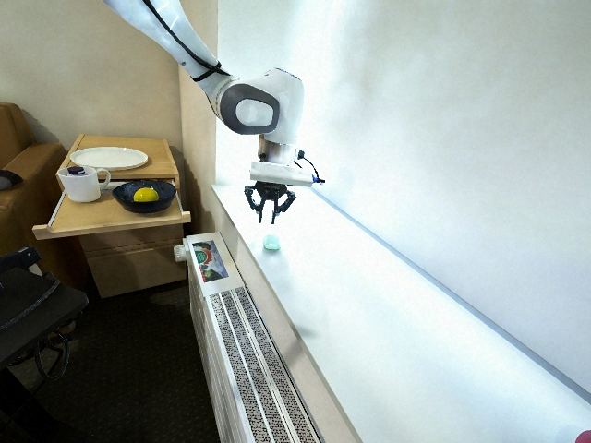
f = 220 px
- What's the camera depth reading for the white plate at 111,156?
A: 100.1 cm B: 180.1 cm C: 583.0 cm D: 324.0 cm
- A
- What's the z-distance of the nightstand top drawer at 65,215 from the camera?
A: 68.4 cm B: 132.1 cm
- A
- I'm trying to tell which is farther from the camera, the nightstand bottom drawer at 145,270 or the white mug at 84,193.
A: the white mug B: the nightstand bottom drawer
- B
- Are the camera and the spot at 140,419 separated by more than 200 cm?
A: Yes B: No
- B
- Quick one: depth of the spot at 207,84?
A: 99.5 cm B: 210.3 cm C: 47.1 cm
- C
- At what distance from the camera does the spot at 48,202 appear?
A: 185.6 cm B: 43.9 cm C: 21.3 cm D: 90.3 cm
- D
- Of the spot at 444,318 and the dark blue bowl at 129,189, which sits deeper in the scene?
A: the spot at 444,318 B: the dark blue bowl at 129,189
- B
